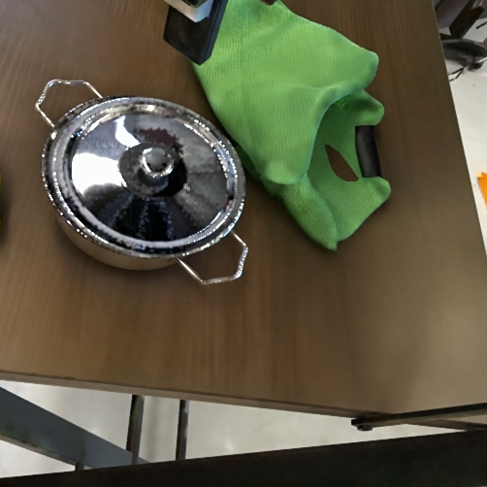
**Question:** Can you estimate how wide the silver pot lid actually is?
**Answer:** approximately 9.9 cm

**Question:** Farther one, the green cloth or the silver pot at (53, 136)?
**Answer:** the green cloth

